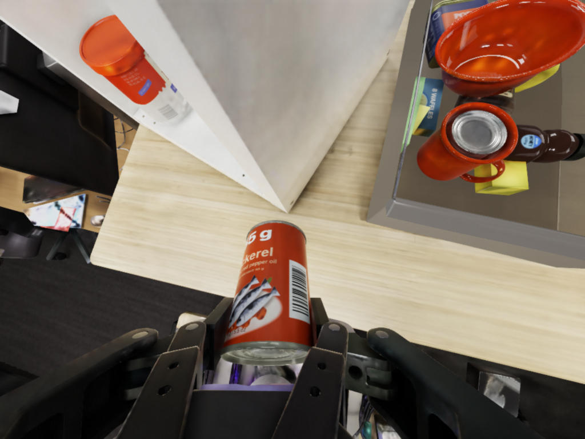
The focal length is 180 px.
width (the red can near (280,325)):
48 mm
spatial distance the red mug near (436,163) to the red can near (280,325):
328 mm
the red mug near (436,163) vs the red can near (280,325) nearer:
The red can
